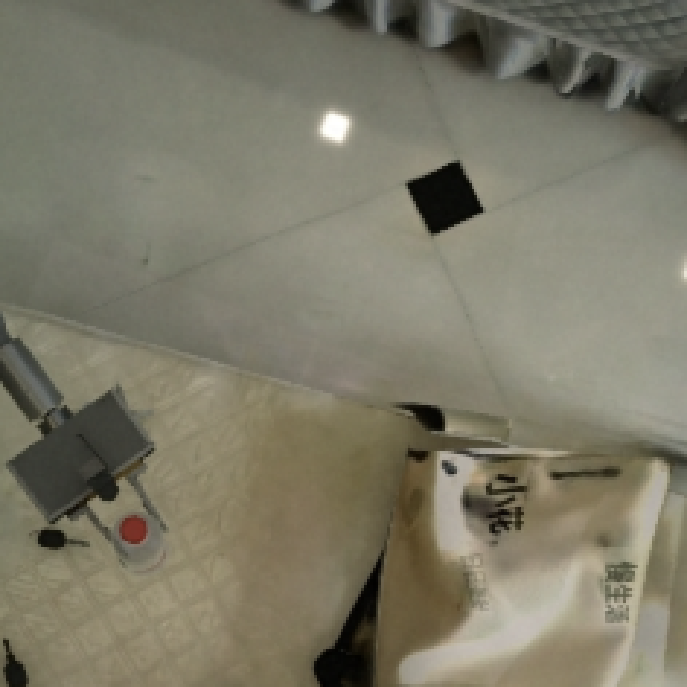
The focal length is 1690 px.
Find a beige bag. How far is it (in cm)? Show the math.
Location: (545, 653)
Edge pixels: (376, 603), (636, 627)
Size in pixels = √((636 - 376)² + (627 - 603)²) = 261 px
Real size ≈ 32.2 cm
Distance from the camera = focal length × real size / size in pixels = 1690 × 32.2 / 261 = 208.5 cm
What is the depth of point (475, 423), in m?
2.170
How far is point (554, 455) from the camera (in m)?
2.127
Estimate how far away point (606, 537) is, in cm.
209.8
